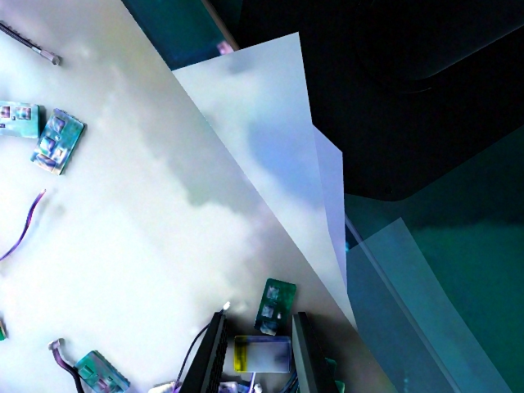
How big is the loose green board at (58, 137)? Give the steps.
Real size ≈ 3.1 cm
Endpoints: (43, 168), (70, 115)
Size in pixels = √((70 − 43)² + (168 − 115)²) = 59 px
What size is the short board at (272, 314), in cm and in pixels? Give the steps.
Real size ≈ 3.2 cm
Endpoints: (267, 334), (282, 281)
Size in pixels = √((282 − 267)² + (334 − 281)²) = 55 px
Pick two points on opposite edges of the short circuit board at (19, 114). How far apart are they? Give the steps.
Real size ≈ 1.8 cm
Endpoints: (18, 136), (21, 102)
Size in pixels = √((21 − 18)² + (136 − 102)²) = 34 px
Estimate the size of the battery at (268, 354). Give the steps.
Real size ≈ 3.3 cm
Endpoints: (234, 354), (291, 354)
Size in pixels = 291 − 234 = 57 px
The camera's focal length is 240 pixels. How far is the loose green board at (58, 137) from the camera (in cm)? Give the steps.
Depth = focal length × real size ÷ size in pixels = 240 × 3.1 ÷ 59 = 12.6 cm
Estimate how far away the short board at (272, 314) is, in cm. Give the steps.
Depth = focal length × real size ÷ size in pixels = 240 × 3.2 ÷ 55 = 14.0 cm
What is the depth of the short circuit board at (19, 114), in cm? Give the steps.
Depth = focal length × real size ÷ size in pixels = 240 × 1.8 ÷ 34 = 12.7 cm
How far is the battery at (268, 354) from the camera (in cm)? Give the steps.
Depth = focal length × real size ÷ size in pixels = 240 × 3.3 ÷ 57 = 13.9 cm
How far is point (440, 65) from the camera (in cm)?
33.1
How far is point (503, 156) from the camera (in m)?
0.804
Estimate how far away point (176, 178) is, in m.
0.133
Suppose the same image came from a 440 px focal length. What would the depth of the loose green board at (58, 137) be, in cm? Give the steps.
Depth = focal length × real size ÷ size in pixels = 440 × 3.1 ÷ 59 = 23.1 cm
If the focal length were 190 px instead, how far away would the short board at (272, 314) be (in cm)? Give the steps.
Depth = focal length × real size ÷ size in pixels = 190 × 3.2 ÷ 55 = 11.1 cm
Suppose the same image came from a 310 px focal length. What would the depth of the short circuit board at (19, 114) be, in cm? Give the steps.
Depth = focal length × real size ÷ size in pixels = 310 × 1.8 ÷ 34 = 16.4 cm
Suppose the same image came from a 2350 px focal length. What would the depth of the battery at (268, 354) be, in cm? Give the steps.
Depth = focal length × real size ÷ size in pixels = 2350 × 3.3 ÷ 57 = 136.1 cm
